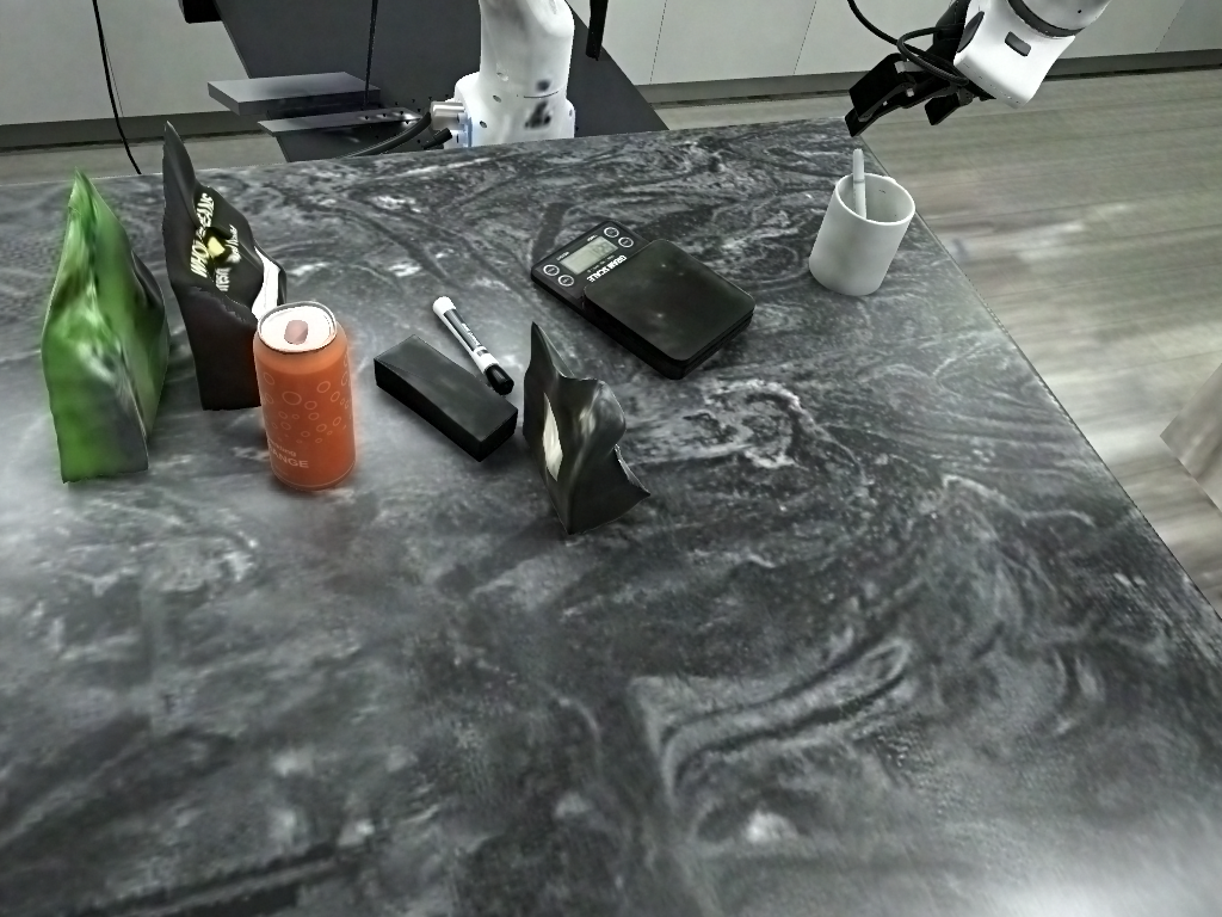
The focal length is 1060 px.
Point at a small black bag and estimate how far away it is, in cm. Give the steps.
Position in the image: (604, 490)
Edges: (531, 323), (614, 520)
Apparent size = √((614 - 531)² + (520 - 323)²) = 214 px
Physical size ≈ 16.9 cm
Distance = focal length · physical size / apparent size = 1060 · 16.9 / 214 = 83.7 cm
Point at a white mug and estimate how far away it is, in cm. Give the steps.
Position in the image: (853, 259)
Edges: (833, 291), (885, 176)
Apparent size = √((885 - 833)² + (291 - 176)²) = 126 px
Physical size ≈ 12.4 cm
Distance = focal length · physical size / apparent size = 1060 · 12.4 / 126 = 104.3 cm
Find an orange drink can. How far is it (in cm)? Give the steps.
Position in the image: (308, 457)
Edges: (260, 402), (351, 390)
Apparent size = √((351 - 260)² + (402 - 390)²) = 92 px
Physical size ≈ 6.6 cm
Distance = focal length · physical size / apparent size = 1060 · 6.6 / 92 = 76.0 cm
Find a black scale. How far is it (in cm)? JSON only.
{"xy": [682, 319], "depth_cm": 99.3}
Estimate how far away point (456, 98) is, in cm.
142.6
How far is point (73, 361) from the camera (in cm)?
72.8
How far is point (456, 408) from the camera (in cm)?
88.3
